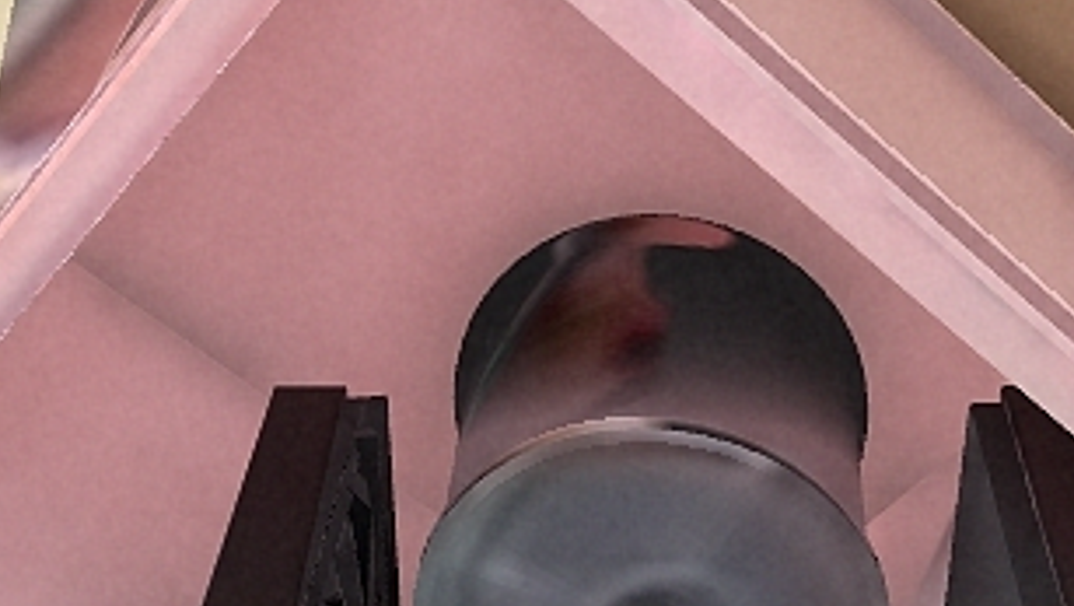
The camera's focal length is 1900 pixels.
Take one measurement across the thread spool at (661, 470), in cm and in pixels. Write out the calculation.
Physical size ≈ 4.3 cm
Edges: (447, 484), (863, 458)
Size in pixels = √((863 - 447)² + (484 - 458)²) = 417 px
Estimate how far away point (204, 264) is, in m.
0.209
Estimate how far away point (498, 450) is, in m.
0.182
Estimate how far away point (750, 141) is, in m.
0.132
